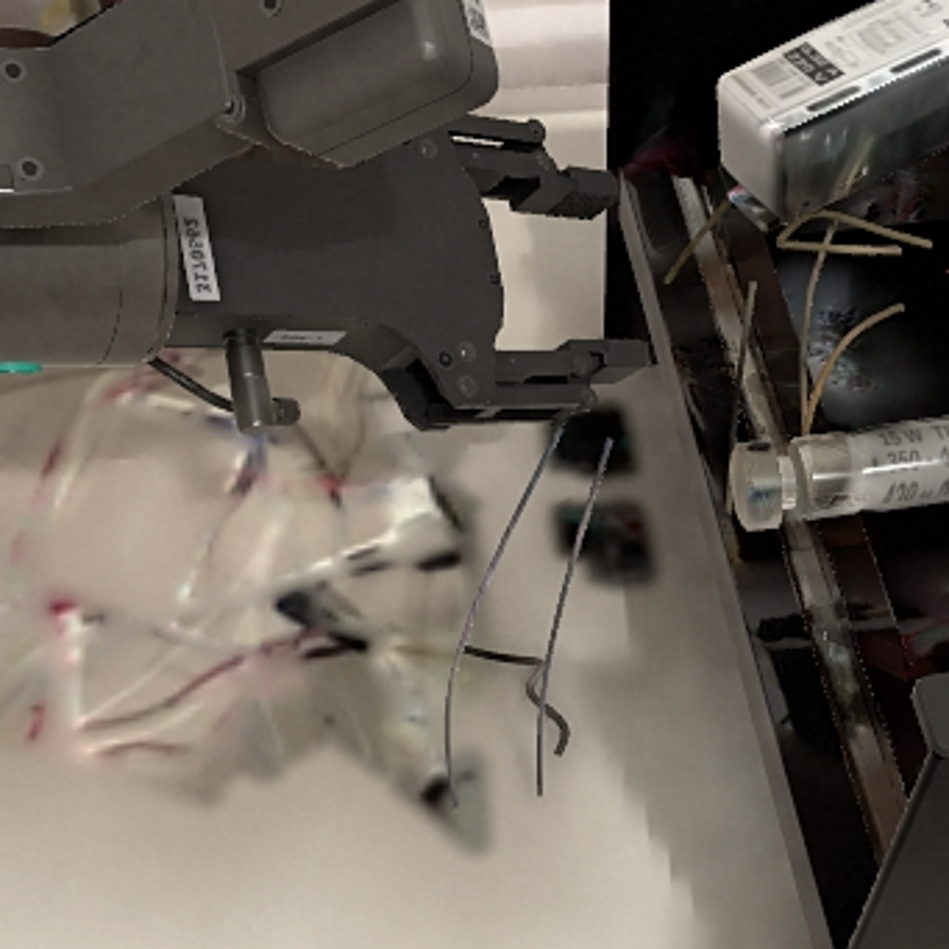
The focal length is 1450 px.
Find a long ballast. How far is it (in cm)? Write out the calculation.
Location: (928, 93)
Opposite edges: (855, 11), (924, 158)
Size in the image = √((924 − 855)² + (158 − 11)²) = 162 px
True size ≈ 4.8 cm
Depth = focal length × true size ÷ size in the image = 1450 × 4.8 ÷ 162 = 43.0 cm
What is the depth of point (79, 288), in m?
0.33
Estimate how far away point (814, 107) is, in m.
0.41
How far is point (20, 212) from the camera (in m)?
0.30
